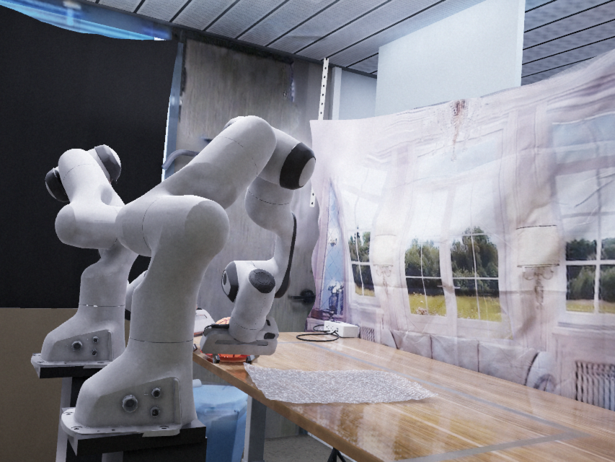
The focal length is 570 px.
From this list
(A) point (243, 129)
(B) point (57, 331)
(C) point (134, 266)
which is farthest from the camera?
(C) point (134, 266)

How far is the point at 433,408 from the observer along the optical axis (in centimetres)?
124.2

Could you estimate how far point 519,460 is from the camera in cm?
95.7

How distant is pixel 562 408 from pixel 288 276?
0.720m

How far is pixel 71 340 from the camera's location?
4.327 feet

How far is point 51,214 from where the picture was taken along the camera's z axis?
284.0 centimetres

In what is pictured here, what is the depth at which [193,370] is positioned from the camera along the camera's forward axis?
3.284 meters

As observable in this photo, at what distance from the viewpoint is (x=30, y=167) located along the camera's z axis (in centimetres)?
278.6

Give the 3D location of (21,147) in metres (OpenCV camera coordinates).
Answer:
(-1.416, -0.412, 2.761)

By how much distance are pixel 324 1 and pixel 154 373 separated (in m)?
2.337

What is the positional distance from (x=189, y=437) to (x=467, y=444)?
0.489 m

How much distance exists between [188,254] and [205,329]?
56.0 centimetres

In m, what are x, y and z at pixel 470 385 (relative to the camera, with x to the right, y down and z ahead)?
(0.427, 0.406, 1.499)

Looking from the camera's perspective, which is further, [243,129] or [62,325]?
[62,325]

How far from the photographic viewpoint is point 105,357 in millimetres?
1348

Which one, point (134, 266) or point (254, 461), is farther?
point (134, 266)

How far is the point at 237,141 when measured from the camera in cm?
105.1
